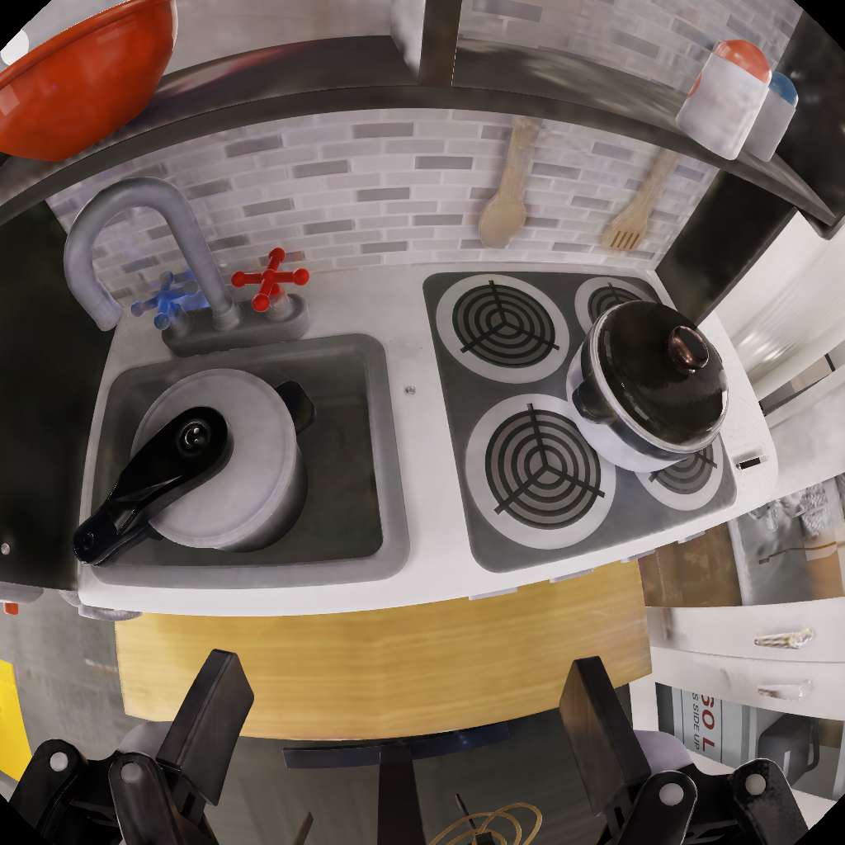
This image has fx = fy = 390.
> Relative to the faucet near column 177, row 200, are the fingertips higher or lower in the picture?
Lower.
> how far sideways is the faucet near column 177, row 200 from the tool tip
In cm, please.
Left by 13.6cm.
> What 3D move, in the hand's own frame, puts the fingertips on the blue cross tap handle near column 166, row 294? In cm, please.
Left by 18.7cm / up by 12.4cm / forward by 17.5cm.
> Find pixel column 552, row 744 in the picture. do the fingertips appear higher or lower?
Higher.
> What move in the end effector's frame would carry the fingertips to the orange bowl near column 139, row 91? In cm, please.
Left by 10.6cm / up by 19.2cm / forward by 3.3cm.
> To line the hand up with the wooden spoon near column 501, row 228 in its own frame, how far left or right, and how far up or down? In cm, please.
Right by 7.2cm / up by 17.7cm.
